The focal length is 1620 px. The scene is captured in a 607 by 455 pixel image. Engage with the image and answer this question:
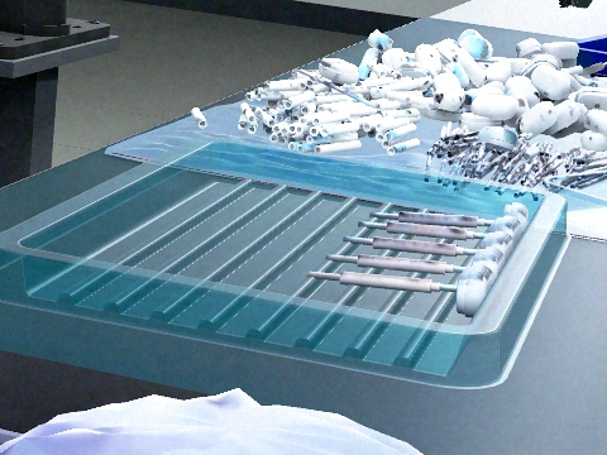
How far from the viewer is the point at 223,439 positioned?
446 mm

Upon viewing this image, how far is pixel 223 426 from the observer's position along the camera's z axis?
0.46 meters

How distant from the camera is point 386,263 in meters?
0.76

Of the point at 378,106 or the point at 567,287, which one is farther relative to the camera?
the point at 378,106

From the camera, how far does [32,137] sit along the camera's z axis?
4.334 feet

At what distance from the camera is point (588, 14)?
7.063 feet

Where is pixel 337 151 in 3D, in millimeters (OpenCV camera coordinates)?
(22, -49, 1042)

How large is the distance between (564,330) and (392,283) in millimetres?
79

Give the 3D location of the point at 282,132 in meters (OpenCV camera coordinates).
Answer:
(-0.014, -0.062, 1.051)

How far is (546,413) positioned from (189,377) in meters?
0.14

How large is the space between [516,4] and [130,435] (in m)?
1.81

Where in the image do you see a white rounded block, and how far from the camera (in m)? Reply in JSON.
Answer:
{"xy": [335, 68], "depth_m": 1.131}

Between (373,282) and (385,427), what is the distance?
0.509 ft

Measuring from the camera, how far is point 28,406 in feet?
1.76

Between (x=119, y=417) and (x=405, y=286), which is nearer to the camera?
(x=119, y=417)

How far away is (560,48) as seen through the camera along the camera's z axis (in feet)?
4.48

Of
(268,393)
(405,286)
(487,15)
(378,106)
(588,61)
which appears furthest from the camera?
(487,15)

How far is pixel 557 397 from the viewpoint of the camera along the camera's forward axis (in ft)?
2.07
